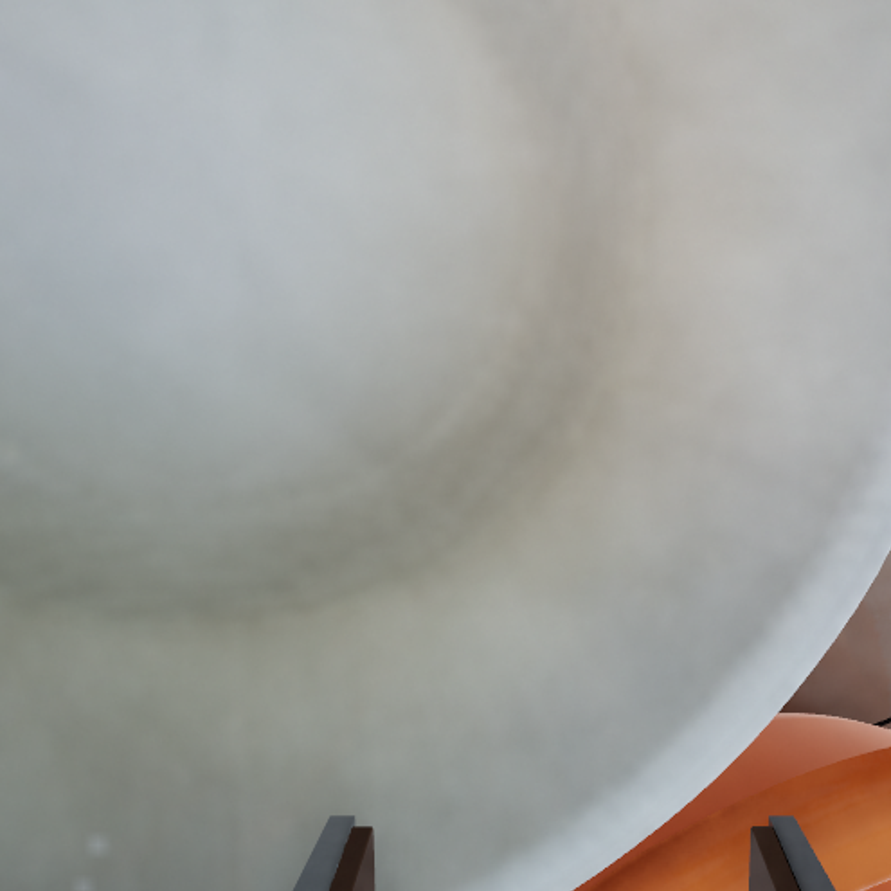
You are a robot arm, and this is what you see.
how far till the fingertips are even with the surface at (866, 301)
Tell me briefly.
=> 5.1cm.
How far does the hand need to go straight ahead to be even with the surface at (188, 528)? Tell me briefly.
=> Approximately 11.4cm.
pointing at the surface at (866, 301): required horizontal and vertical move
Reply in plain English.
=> 6.0cm to the right and 8.4cm up to line up with the surface at (866, 301).
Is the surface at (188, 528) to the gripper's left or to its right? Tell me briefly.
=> Left, judging by the image.
